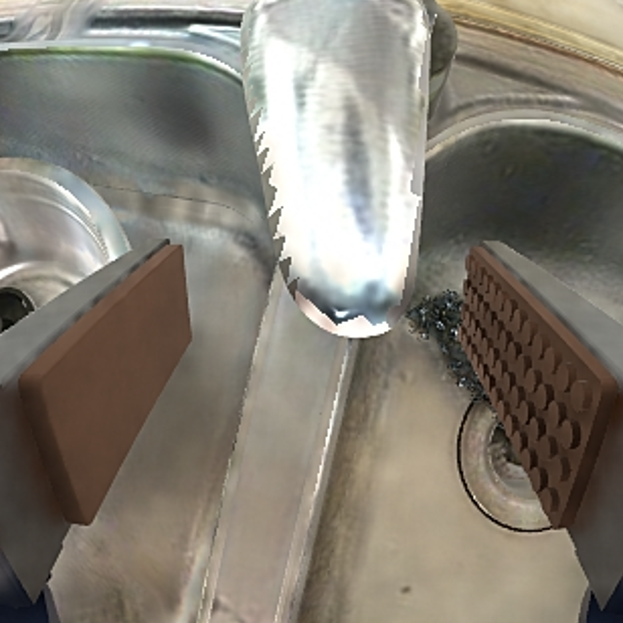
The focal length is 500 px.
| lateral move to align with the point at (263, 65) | left: 1.4 centimeters |
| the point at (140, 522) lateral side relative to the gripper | left |
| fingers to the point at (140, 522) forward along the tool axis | 12.5 centimeters |
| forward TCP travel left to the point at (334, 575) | 10.2 centimeters |
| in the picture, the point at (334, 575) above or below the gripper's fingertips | below |
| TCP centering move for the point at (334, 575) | right: 0.0 centimeters, down: 21.5 centimeters |
